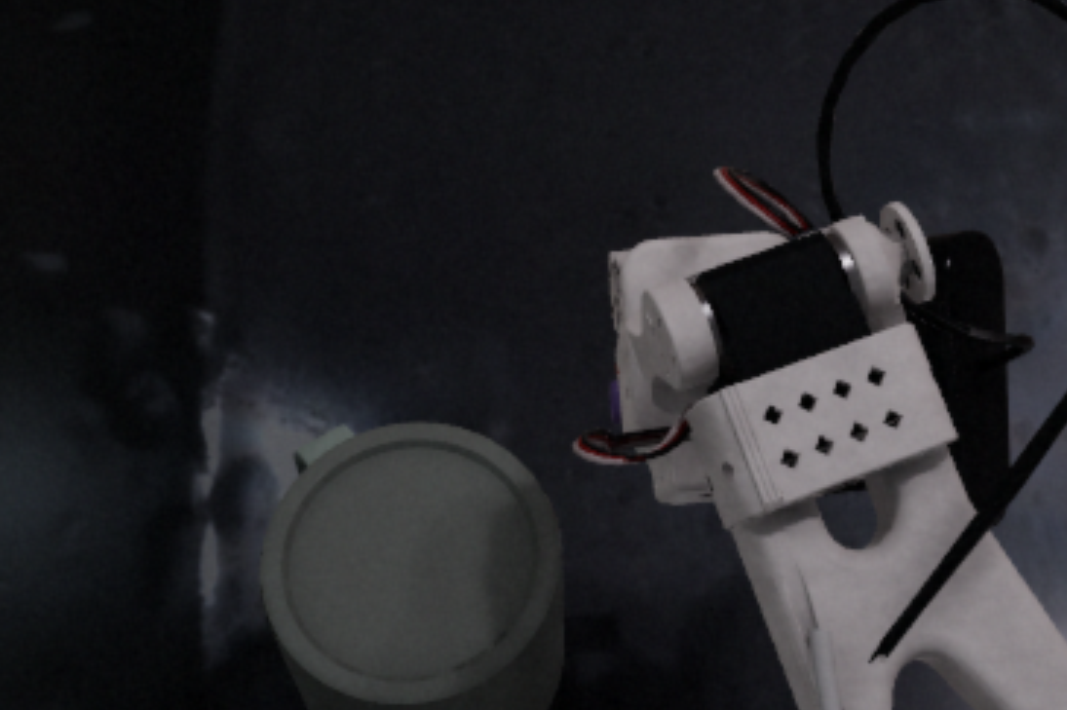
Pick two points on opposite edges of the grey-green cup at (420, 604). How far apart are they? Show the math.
Actual size ~ 8.6 cm
Edge pixels: (263, 604), (563, 604)
Size in pixels = 563 - 263 = 300 px
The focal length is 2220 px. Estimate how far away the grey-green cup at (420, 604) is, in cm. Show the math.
Distance from the camera = focal length * actual size / size in pixels = 2220 * 8.6 / 300 = 63.6 cm
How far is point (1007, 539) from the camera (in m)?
0.770
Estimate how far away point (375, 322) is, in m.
0.792
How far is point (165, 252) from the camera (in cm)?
79.9
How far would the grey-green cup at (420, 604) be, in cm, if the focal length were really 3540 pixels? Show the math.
Distance from the camera = focal length * actual size / size in pixels = 3540 * 8.6 / 300 = 101.5 cm
